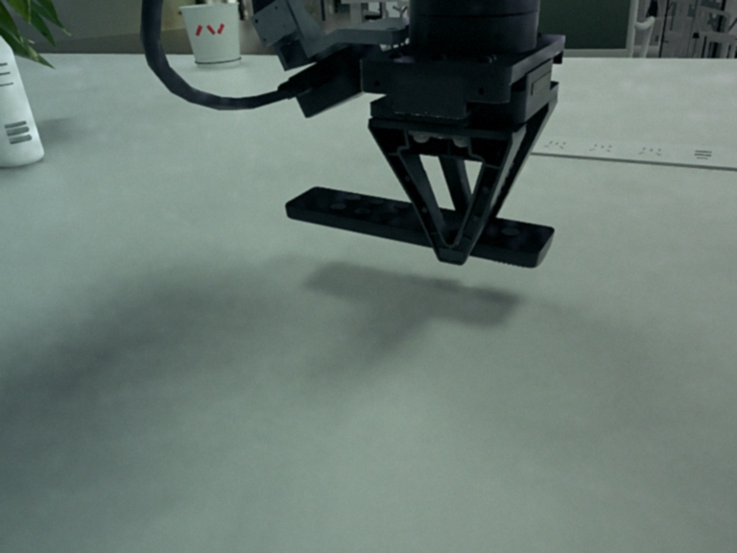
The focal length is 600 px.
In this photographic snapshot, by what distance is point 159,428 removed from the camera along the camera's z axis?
0.244m

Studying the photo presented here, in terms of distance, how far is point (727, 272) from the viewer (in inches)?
13.06

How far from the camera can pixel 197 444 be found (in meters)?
0.235

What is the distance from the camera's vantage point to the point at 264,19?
0.287 metres

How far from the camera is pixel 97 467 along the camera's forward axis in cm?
22.7

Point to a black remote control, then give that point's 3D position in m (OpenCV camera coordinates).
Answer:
(359, 211), at (-0.005, -0.036, 0.334)

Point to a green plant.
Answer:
(48, 13)

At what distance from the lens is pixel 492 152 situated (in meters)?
0.265

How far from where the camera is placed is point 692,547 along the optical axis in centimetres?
18.1

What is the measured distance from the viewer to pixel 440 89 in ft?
0.777

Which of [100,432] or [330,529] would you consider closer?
[330,529]

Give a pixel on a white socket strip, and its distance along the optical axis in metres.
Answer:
(564, 150), 0.547 metres

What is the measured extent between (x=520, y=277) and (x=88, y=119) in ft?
2.321

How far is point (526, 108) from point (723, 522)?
0.544 ft

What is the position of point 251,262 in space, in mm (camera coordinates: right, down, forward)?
(-74, -9, 380)

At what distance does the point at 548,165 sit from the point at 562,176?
0.031 meters

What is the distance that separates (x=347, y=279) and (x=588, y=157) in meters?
0.290

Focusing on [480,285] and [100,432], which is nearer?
[100,432]

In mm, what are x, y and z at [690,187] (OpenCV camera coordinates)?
(242, -67, 451)

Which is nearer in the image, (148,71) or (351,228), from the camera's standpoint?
(351,228)

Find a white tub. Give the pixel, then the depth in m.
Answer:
[209, 23], 1.158 m
